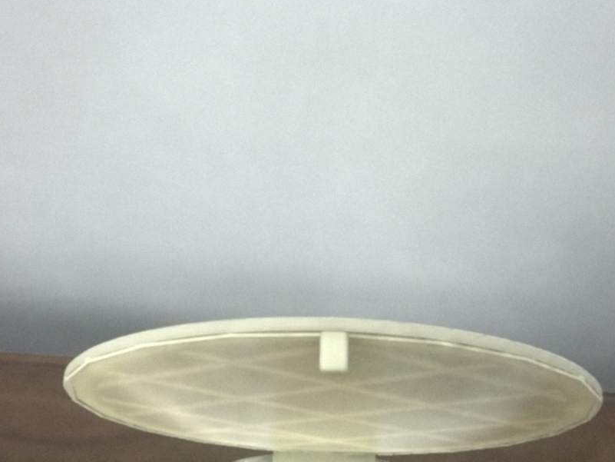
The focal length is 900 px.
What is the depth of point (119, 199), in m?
0.474
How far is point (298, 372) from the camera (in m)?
0.150
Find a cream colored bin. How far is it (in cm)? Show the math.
Location: (230, 392)
Edges: (65, 389), (601, 389)
Size in the image = 601 - 65 = 536 px
Actual size ≈ 9.5 cm
Distance = focal length * actual size / size in the image = 900 * 9.5 / 536 = 16.0 cm
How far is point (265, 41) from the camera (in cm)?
38.2
